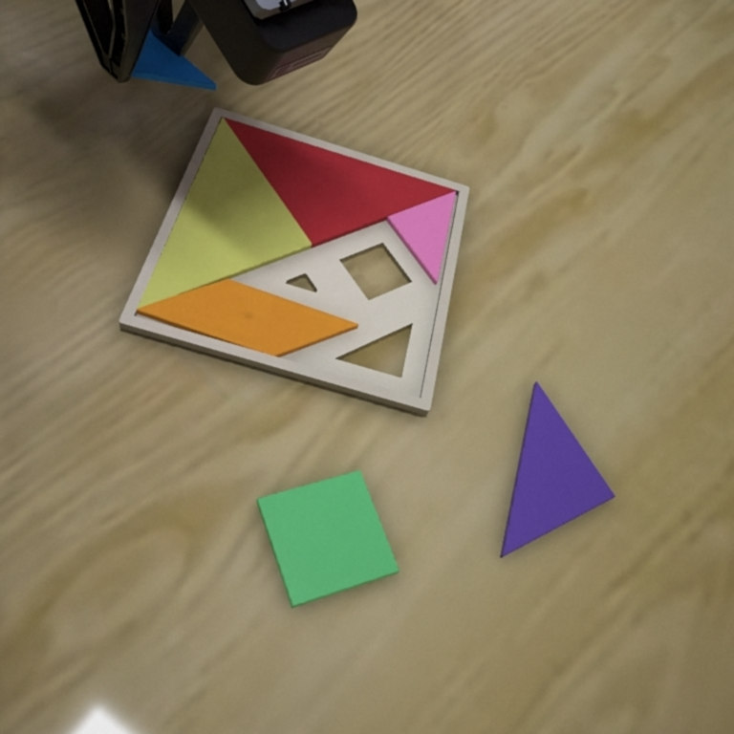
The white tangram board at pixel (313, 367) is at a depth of 13.1 inches.
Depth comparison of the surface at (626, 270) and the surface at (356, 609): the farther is the surface at (626, 270).
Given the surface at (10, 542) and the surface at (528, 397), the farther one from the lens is the surface at (528, 397).
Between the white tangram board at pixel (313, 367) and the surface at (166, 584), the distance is 3.9 inches.
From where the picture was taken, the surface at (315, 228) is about 14.5 inches away.
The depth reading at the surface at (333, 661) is 11.2 inches.
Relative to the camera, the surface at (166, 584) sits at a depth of 11.3 inches.
